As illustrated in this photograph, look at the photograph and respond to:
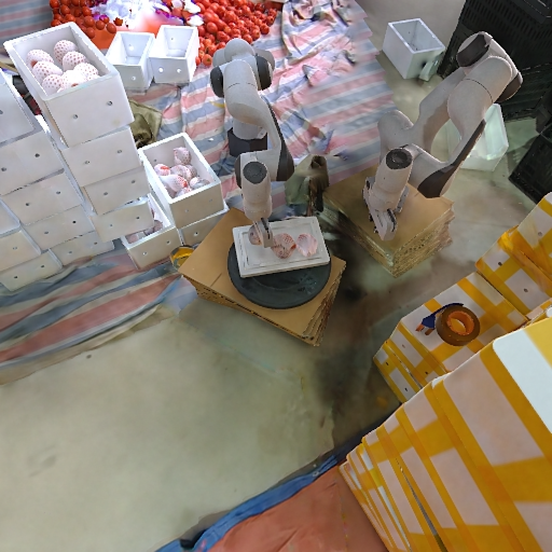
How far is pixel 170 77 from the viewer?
2.315 m

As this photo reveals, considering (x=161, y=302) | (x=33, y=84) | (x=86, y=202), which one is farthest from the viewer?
(x=161, y=302)

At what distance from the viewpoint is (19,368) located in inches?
57.60

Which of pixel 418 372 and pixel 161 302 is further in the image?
pixel 161 302

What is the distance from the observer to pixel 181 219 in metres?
1.584

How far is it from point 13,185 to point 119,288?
0.529 metres

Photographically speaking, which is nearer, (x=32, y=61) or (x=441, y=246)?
(x=32, y=61)

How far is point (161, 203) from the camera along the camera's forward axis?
1.695 meters

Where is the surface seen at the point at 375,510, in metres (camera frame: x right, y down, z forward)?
(0.271, 0.637, 1.091)

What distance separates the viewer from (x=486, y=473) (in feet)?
1.654

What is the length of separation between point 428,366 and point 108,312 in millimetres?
1203

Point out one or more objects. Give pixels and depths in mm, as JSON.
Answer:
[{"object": "taped box", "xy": [522, 281], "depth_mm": 1180}, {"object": "dark turntable", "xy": [272, 291], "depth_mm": 1433}]

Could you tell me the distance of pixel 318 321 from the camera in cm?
143.9

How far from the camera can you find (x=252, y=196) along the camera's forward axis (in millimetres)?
1160

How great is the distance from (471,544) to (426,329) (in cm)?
66.2

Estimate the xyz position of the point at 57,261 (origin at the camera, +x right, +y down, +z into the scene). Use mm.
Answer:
(-898, -60, 1652)

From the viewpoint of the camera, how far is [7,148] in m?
1.194

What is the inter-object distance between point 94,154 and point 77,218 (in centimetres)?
37.4
